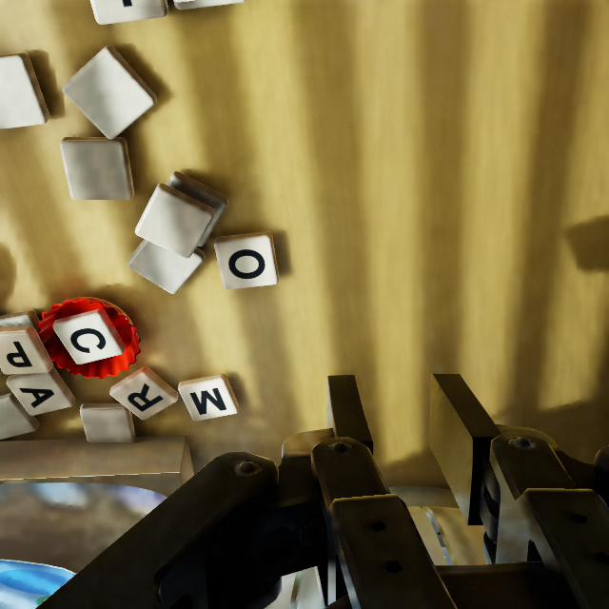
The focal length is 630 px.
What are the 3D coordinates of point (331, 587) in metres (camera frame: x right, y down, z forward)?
(0.004, 0.046, 0.104)

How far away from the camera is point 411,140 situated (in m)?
0.187

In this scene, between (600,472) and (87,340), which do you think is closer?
(600,472)

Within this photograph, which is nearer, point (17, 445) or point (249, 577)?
point (249, 577)

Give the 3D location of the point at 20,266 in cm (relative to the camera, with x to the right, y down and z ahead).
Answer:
(-9.4, -1.2, 20.9)

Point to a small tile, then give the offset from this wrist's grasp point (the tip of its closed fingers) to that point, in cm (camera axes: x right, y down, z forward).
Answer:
(209, 391), offset (-5.9, 0.5, 6.8)

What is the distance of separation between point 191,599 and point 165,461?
0.152 metres

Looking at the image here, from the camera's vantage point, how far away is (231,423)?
0.254m

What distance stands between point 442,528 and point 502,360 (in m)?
0.065

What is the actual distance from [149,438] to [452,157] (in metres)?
0.159

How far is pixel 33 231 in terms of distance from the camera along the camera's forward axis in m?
0.202

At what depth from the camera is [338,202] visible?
199 mm

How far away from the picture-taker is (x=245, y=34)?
0.169 meters

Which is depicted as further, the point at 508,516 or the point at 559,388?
the point at 559,388

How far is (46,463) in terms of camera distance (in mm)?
246

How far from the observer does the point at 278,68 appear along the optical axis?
0.175 metres

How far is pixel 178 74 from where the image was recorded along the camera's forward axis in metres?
0.175

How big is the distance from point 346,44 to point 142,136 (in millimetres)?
64
